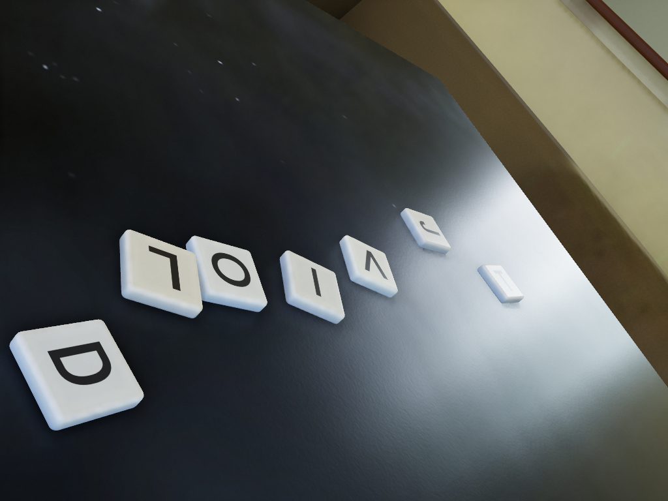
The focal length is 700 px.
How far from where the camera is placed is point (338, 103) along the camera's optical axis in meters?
0.33

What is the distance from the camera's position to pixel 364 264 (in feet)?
0.74

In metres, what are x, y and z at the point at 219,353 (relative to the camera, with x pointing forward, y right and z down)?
(0.159, -0.026, 0.023)

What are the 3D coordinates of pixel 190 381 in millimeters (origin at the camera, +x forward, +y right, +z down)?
(147, -30, 27)

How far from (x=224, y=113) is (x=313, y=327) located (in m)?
0.09

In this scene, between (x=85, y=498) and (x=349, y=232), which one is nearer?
(x=85, y=498)

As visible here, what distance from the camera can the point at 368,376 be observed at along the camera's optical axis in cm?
19.3

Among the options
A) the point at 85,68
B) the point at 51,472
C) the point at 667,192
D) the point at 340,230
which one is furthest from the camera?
the point at 667,192

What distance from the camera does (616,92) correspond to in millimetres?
1781

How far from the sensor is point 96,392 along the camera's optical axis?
12.5cm

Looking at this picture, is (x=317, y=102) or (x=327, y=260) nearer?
(x=327, y=260)

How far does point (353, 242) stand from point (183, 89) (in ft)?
0.25

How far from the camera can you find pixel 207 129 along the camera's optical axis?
22.6cm

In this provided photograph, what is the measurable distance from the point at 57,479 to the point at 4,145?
0.08 m

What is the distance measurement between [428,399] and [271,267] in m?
0.06

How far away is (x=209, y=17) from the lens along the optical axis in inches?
11.49

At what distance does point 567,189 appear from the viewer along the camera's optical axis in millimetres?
1659
